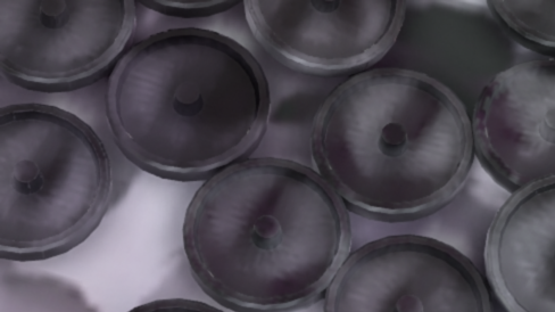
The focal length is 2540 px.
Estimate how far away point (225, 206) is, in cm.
52.5
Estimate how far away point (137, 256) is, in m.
0.52
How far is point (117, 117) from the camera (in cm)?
53.0
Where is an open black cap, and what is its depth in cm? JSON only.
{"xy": [179, 124], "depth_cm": 53.3}
